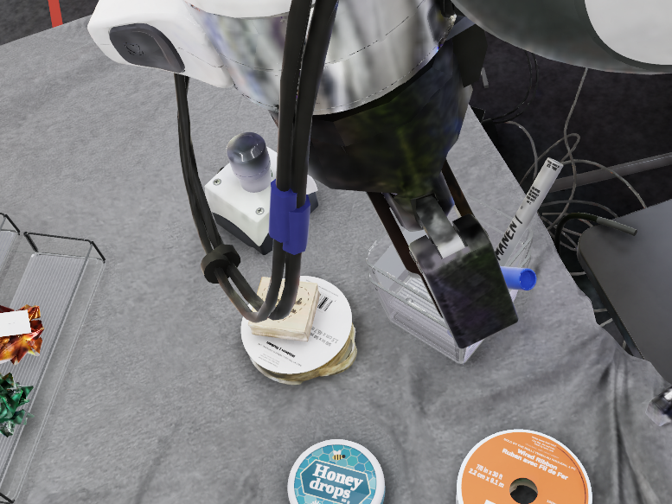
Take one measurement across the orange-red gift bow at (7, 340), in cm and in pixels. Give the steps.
Real span ≈ 5.1 cm
Edge pixels: (7, 307), (7, 361)
Apparent span = 361 - 307 = 54 px
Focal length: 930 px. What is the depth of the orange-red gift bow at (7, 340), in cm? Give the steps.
Distance = focal length · real span / apparent span = 930 · 5.1 / 54 = 87.8 cm
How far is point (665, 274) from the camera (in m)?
0.80
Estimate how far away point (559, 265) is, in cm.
82.5
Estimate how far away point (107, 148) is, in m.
0.99
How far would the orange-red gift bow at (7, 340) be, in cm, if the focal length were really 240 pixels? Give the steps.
Distance = focal length · real span / apparent span = 240 · 5.1 / 54 = 22.7 cm
